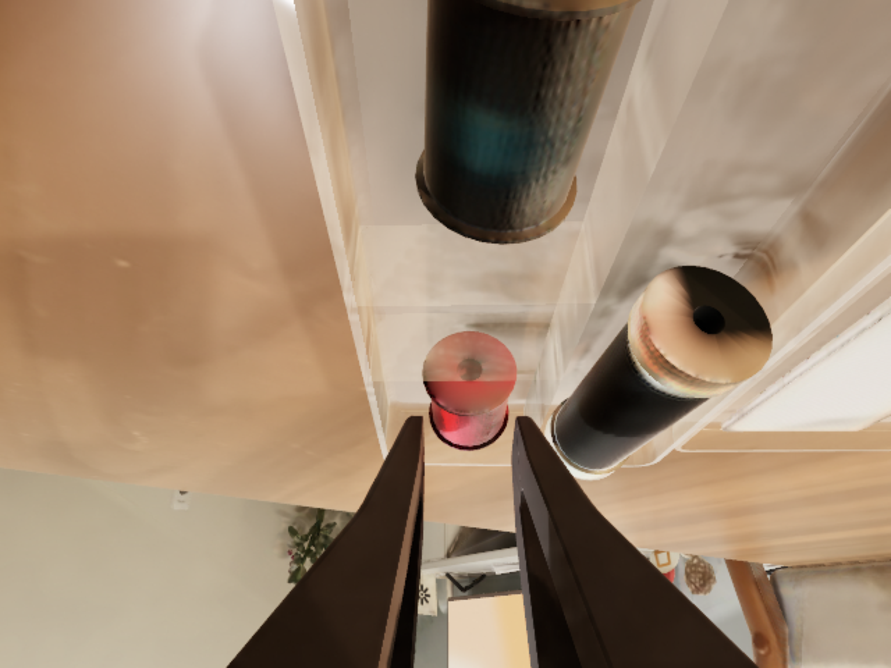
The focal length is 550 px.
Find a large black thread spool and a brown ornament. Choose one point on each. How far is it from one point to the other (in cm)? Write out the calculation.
Large black thread spool: at (692, 338), depth ≈ 8.2 cm
Brown ornament: at (702, 586), depth ≈ 143.9 cm
Offset across the image ≈ 90.9 cm
Depth offset = 143.9 − 8.2 = 135.7 cm
Distance = √(offset across the image² + depth offset²) = √(90.9² + 135.7²) = 163.3 cm
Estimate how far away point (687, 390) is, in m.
0.08
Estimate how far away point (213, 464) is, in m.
0.20
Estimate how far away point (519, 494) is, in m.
0.11
